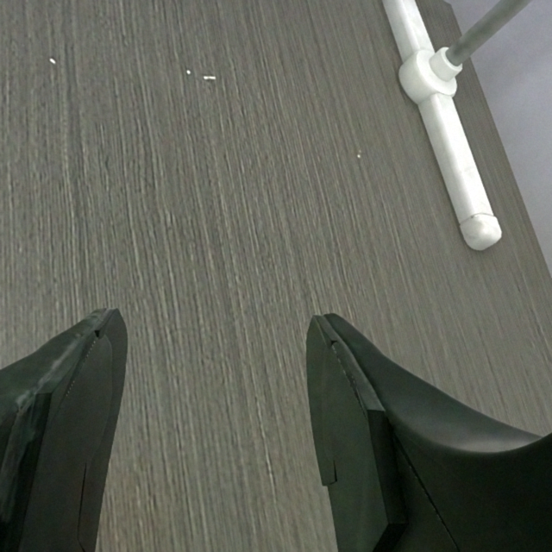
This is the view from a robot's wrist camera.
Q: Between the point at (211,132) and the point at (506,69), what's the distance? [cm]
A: About 41.4 centimeters.
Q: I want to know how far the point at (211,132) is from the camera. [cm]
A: About 45.8 centimeters.
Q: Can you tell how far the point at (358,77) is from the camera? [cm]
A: About 59.7 centimeters.
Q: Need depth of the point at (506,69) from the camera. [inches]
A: About 27.9 inches.
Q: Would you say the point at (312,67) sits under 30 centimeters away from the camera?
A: Nope.
